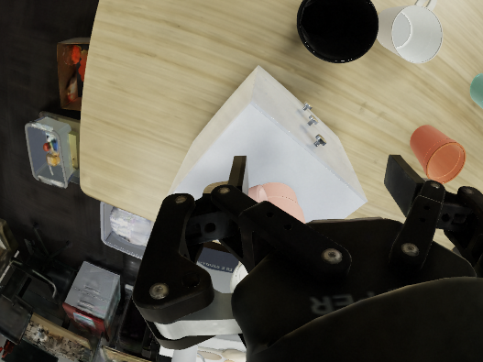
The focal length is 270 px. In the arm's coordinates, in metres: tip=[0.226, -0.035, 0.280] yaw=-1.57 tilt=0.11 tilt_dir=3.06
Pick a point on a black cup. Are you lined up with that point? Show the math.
Black cup: pixel (342, 11)
Spot straight below the gripper: (290, 74)
Error right in the picture ≈ 0.055 m
Error up in the picture ≈ 0.094 m
Picture right, in the arm's axes = (cos(yaw), sin(yaw)) = (cos(-1.57), sin(-1.57)) = (0.001, -1.000)
Picture up, in the arm's axes = (-sin(yaw), cos(yaw)) = (1.000, 0.001)
Move = error right × picture right + error up × picture up = 0.055 × (0.001, -1.000) + 0.094 × (1.000, 0.001) = (0.094, -0.055) m
Goal = tip + move = (0.226, -0.035) + (0.094, -0.055) = (0.320, -0.090) m
Distance to move = √(0.094² + (-0.055)²) = 0.109 m
Lined up (within 0.02 m)? 0.109 ≥ 0.02, so no
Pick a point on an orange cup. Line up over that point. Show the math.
Orange cup: pixel (437, 148)
Spot straight below the gripper: (290, 74)
Error right in the picture ≈ 0.212 m
Error up in the picture ≈ -0.072 m
Picture right, in the arm's axes = (cos(yaw), sin(yaw)) = (cos(-1.57), sin(-1.57)) = (0.001, -1.000)
Picture up, in the arm's axes = (-sin(yaw), cos(yaw)) = (1.000, 0.001)
Move = error right × picture right + error up × picture up = 0.212 × (0.001, -1.000) + (-0.072) × (1.000, 0.001) = (-0.072, -0.212) m
Goal = tip + move = (0.226, -0.035) + (-0.072, -0.212) = (0.154, -0.247) m
Distance to move = √((-0.072)² + (-0.212)²) = 0.224 m
Lined up already (within 0.02 m)? 0.224 ≥ 0.02, so no
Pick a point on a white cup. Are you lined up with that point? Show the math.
White cup: pixel (410, 37)
Spot straight below the gripper: (290, 74)
Error right in the picture ≈ 0.174 m
Error up in the picture ≈ 0.072 m
Picture right, in the arm's axes = (cos(yaw), sin(yaw)) = (cos(-1.57), sin(-1.57)) = (0.001, -1.000)
Picture up, in the arm's axes = (-sin(yaw), cos(yaw)) = (1.000, 0.001)
Move = error right × picture right + error up × picture up = 0.174 × (0.001, -1.000) + 0.072 × (1.000, 0.001) = (0.072, -0.174) m
Goal = tip + move = (0.226, -0.035) + (0.072, -0.174) = (0.298, -0.209) m
Distance to move = √(0.072² + (-0.174)²) = 0.188 m
Lined up (within 0.02 m)? 0.188 ≥ 0.02, so no
